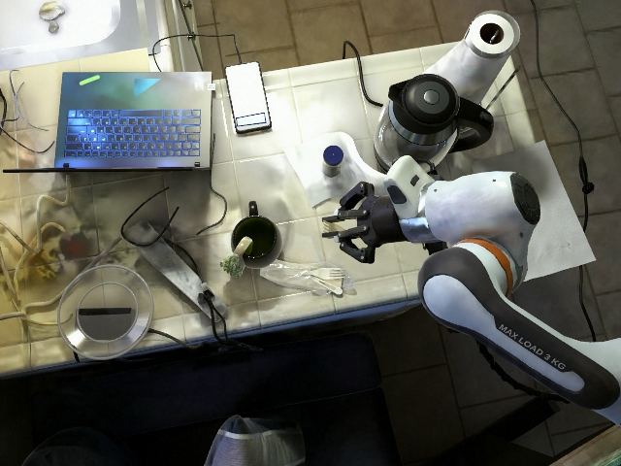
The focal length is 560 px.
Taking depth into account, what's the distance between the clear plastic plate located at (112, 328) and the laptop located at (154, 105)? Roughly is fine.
0.5 m.

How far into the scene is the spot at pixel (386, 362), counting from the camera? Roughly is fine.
2.0 m.

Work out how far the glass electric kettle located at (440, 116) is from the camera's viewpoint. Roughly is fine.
1.0 m.

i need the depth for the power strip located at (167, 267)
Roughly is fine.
1.1 m.

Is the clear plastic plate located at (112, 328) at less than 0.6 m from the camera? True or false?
False.

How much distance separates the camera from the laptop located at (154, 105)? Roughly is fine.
1.2 m.

